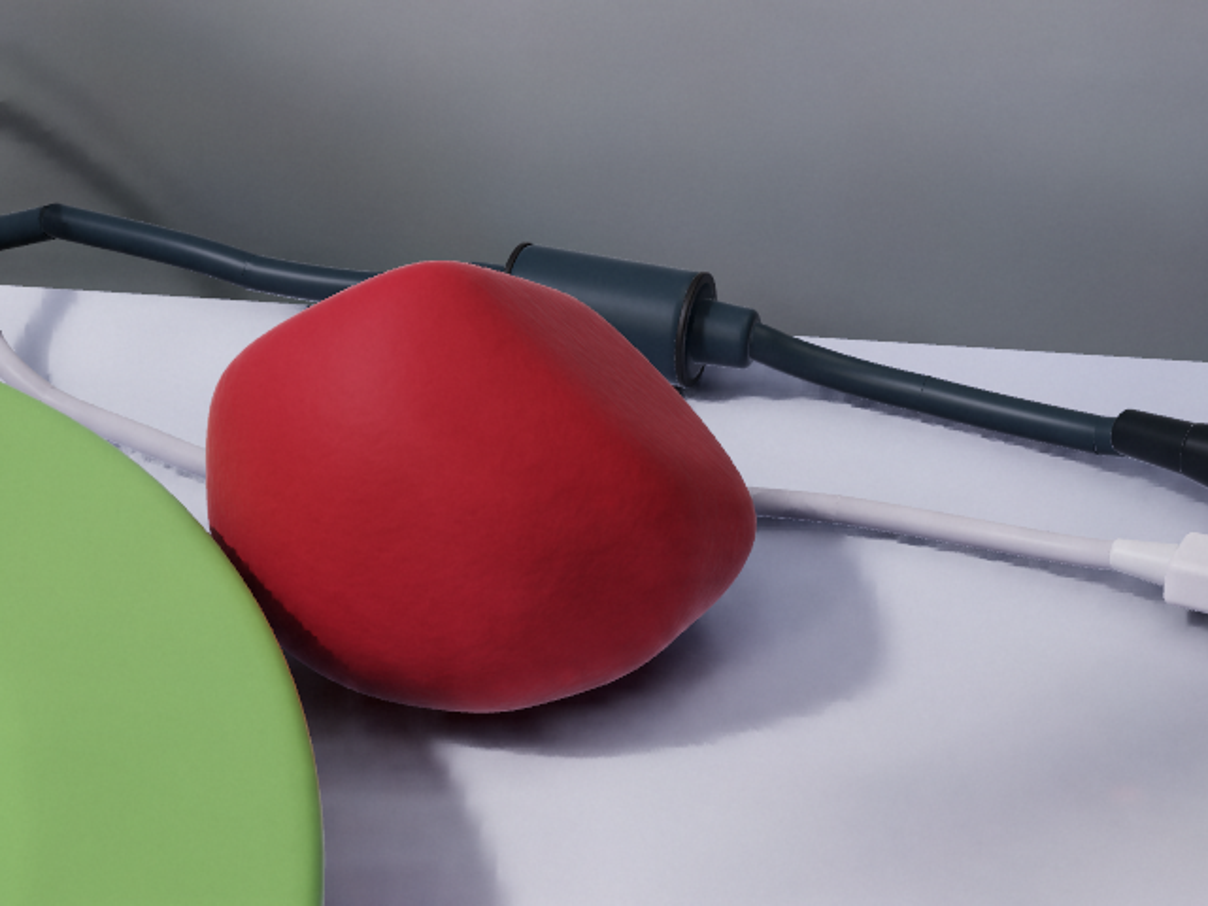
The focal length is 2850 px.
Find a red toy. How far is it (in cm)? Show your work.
Pixel: (506, 565)
Endpoints: (342, 290), (590, 688)
Apparent size = sqrt((590 - 342)**2 + (688 - 290)**2) = 469 px
True size ~ 4.9 cm
Depth = focal length * true size / apparent size = 2850 * 4.9 / 469 = 29.8 cm
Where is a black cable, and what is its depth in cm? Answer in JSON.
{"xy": [671, 302], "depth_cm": 37.5}
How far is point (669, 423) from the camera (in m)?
0.305
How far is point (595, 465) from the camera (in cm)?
28.6
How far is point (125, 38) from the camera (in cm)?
44.1
